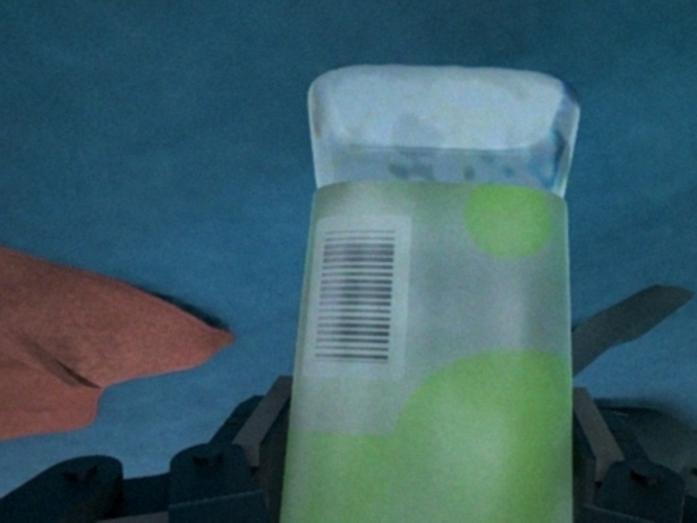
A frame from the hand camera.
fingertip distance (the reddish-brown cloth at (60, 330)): 199 mm
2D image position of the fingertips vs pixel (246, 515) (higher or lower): higher
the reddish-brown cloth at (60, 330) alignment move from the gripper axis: 158 mm left, 16 mm down
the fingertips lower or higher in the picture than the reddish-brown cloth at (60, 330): lower
